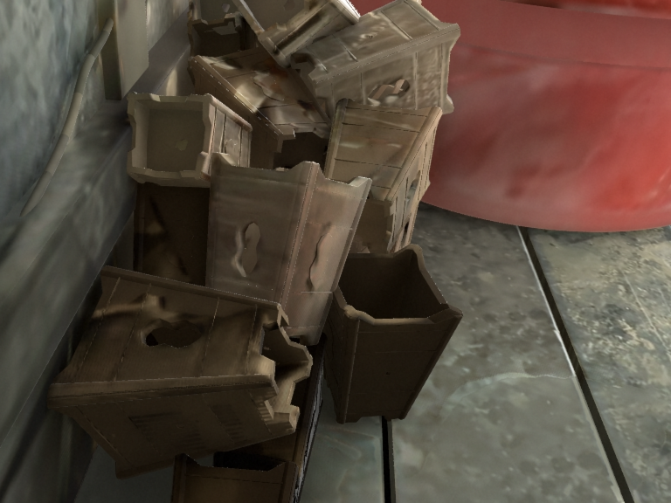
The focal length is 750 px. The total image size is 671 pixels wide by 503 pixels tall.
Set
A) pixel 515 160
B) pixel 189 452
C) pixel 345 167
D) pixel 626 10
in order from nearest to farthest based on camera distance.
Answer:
pixel 189 452
pixel 345 167
pixel 626 10
pixel 515 160

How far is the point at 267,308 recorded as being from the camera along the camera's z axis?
1.590 ft

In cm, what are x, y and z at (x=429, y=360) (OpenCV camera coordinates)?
(7.2, 8.3, 57.8)

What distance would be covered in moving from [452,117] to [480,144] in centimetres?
4.5

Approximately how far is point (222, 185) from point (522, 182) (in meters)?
0.451

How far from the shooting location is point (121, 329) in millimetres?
488

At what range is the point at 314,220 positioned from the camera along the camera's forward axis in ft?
1.726

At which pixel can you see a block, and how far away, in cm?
(148, 121), 57.1 cm

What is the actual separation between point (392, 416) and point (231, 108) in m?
0.296

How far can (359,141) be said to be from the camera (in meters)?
0.628

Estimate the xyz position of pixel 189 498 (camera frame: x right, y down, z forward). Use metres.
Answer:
(-0.088, 0.148, 0.453)

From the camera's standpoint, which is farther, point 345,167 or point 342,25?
point 342,25

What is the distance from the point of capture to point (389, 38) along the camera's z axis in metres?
0.663

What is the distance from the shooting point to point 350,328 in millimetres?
542

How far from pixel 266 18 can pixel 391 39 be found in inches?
4.62

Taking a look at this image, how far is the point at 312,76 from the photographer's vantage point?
2.132ft

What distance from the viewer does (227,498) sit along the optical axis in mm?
454

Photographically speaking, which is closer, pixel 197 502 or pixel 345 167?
pixel 197 502
